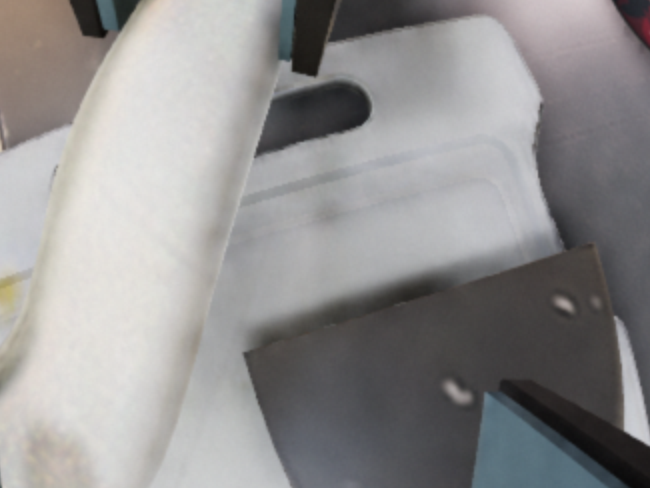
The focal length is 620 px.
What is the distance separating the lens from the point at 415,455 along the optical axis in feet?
0.477

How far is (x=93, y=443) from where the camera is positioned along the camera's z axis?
76 mm

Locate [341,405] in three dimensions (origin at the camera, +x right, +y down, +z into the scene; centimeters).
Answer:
(0.4, 3.9, 14.7)

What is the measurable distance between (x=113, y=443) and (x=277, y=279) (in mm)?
89

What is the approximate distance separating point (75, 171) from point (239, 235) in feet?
0.269

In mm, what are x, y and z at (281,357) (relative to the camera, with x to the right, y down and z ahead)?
(-11, 28, 149)

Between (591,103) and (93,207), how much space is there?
16.7cm

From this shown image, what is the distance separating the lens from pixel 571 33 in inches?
7.76

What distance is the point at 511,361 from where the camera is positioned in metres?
0.152

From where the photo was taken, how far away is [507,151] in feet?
0.578

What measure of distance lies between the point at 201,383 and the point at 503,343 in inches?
3.12

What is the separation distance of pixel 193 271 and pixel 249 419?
0.264ft

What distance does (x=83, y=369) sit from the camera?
78 millimetres

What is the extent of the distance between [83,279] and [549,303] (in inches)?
4.71

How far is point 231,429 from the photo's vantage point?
153 mm

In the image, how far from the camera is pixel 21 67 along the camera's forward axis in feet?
0.601

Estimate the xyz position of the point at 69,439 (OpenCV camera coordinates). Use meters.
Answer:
(-0.035, 0.026, 0.076)

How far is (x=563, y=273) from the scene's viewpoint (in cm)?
15.8
